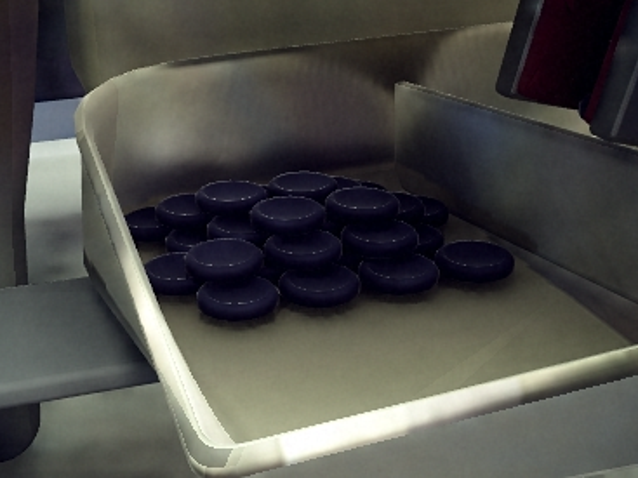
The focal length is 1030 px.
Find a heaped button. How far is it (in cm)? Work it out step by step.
Position in the image: (268, 219)
Edges: (250, 216), (324, 216)
Size in pixels = 324 - 250 = 74 px
True size ~ 1.4 cm
Depth = focal length * true size / size in pixels = 1030 * 1.4 / 74 = 19.5 cm
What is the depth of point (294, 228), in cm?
19.5
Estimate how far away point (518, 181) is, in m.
0.197
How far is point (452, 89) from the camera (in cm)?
24.5
